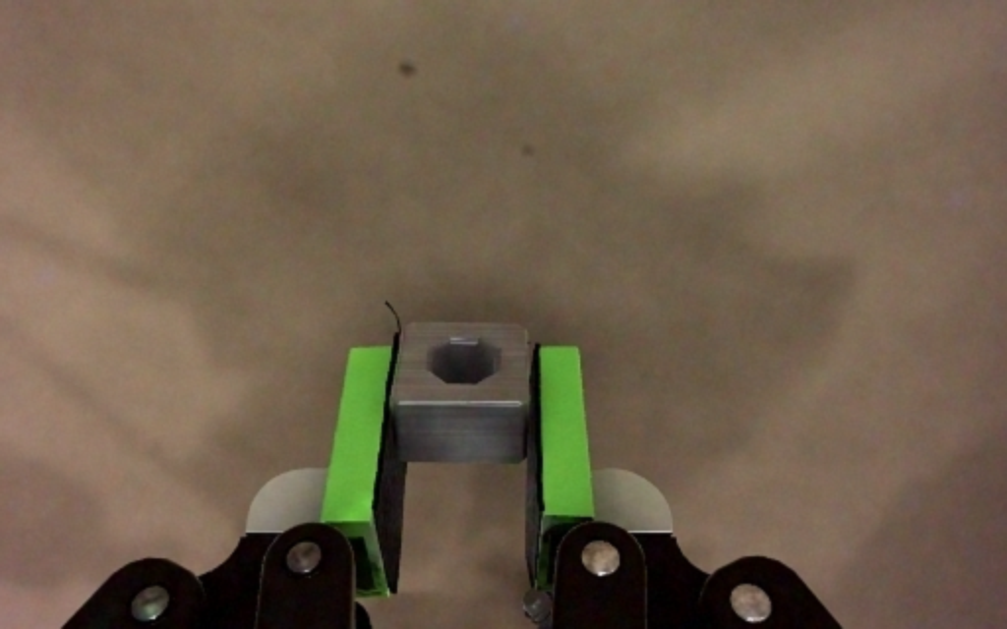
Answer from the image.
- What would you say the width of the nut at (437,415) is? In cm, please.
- 2.1 cm
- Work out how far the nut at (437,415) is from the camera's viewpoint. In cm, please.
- 11.8 cm
